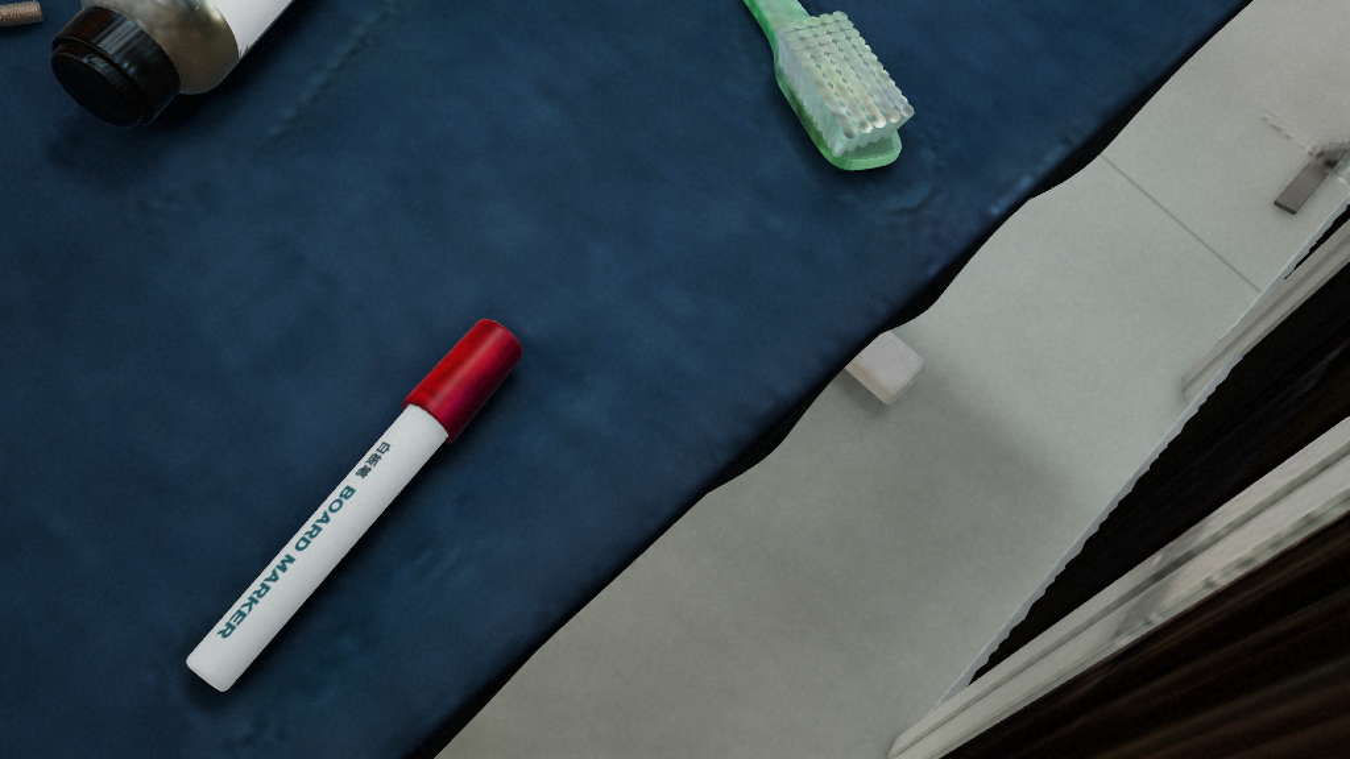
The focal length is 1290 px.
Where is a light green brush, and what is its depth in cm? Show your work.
Pixel: (837, 117)
Edges: (788, 101), (868, 46)
Size in the image = √((868 - 788)² + (101 - 46)²) = 97 px
Actual size ≈ 3.8 cm
Distance = focal length × actual size / size in the image = 1290 × 3.8 / 97 = 50.5 cm
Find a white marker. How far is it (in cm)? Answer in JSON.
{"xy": [319, 540], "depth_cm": 39.1}
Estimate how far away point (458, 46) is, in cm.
50.5
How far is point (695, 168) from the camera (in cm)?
49.4
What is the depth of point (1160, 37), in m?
0.559
